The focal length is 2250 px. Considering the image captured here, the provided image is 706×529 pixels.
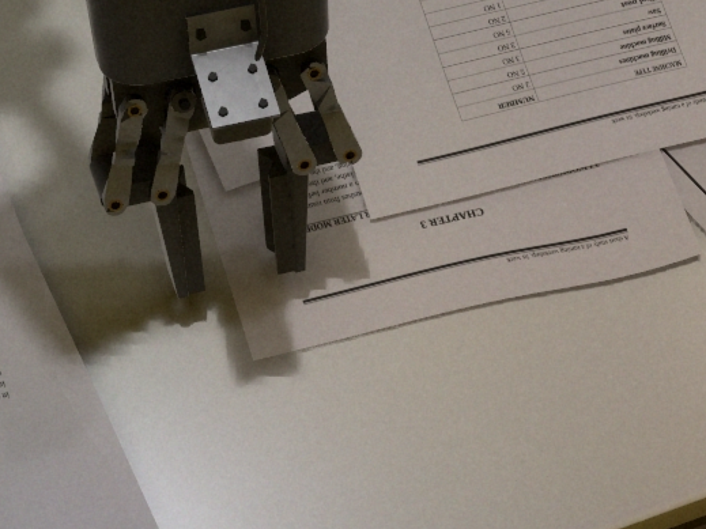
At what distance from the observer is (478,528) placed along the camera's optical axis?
95.1 cm

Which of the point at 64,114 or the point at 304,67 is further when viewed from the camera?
the point at 64,114

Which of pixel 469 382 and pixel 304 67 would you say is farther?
pixel 469 382

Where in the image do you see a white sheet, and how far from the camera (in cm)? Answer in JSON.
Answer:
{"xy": [584, 218], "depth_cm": 102.3}

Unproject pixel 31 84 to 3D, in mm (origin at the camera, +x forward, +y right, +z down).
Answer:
(1040, -148, -83)

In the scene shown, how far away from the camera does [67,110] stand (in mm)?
1035

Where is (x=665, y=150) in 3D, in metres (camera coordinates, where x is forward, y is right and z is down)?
(1.044, 0.145, -0.053)

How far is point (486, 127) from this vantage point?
3.404 feet

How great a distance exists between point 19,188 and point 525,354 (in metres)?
0.239

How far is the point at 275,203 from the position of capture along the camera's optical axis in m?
0.956

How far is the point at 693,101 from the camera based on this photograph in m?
1.052

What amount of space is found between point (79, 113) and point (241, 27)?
7.09 inches

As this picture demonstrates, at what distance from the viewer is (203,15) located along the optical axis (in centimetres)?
87.0

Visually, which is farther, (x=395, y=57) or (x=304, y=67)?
(x=395, y=57)

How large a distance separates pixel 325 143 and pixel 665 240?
0.176m

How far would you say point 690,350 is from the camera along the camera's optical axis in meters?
0.998

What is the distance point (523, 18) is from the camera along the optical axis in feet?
3.481

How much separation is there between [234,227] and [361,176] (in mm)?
63
